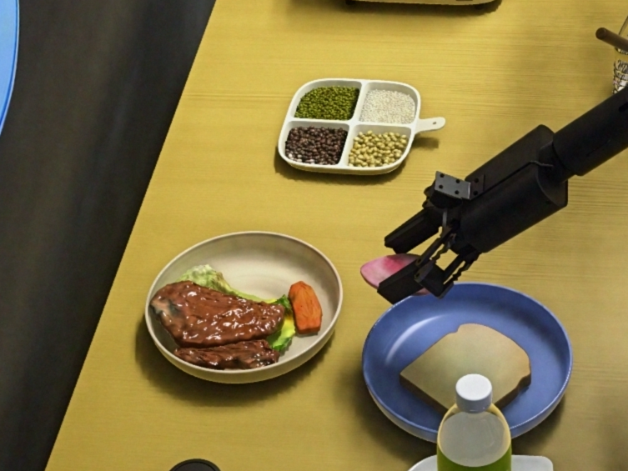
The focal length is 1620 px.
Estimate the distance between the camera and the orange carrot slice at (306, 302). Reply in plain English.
1.71 metres or so.

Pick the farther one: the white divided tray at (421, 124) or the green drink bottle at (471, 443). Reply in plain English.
The white divided tray is further away.

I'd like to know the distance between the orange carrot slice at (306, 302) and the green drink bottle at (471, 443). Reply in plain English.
Close to 0.40 metres.

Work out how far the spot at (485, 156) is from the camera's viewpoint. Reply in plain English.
I'd say 1.88 metres.

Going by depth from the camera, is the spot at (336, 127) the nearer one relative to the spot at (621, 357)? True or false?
false

